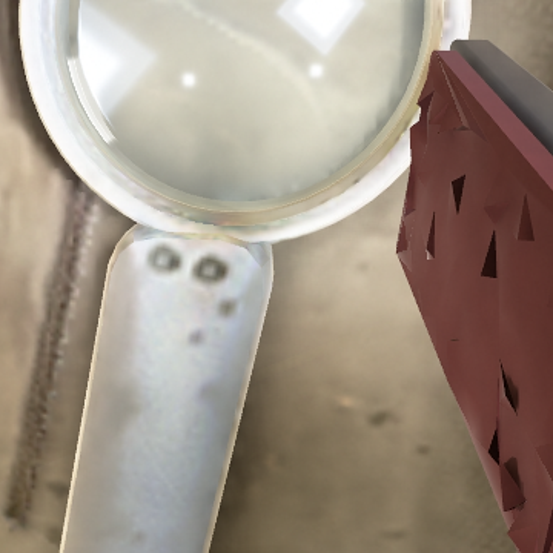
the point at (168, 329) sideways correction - left 0.3 centimetres
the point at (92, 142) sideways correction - left 1.7 centimetres
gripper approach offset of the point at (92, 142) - 6.1 centimetres
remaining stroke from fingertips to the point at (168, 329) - 4.3 centimetres
